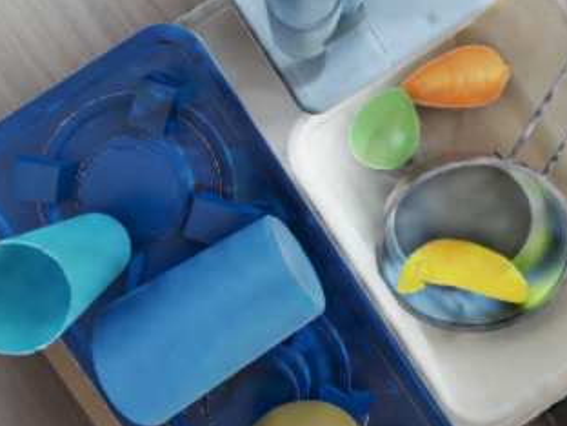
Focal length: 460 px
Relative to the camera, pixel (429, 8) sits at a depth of 17.0 cm.
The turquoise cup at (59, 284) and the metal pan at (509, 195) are 21.6 cm apart.
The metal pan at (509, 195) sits 24.2 cm from the camera.
